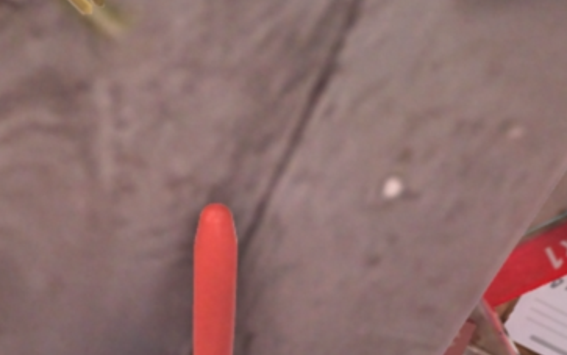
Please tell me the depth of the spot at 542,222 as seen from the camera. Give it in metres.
about 0.989 m
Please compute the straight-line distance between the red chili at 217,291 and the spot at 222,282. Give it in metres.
about 0.002 m
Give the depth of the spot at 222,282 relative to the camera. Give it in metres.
about 0.113 m
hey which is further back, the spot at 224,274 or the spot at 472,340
the spot at 472,340
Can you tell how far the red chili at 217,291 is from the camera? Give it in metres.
about 0.114 m
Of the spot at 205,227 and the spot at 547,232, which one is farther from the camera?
the spot at 547,232
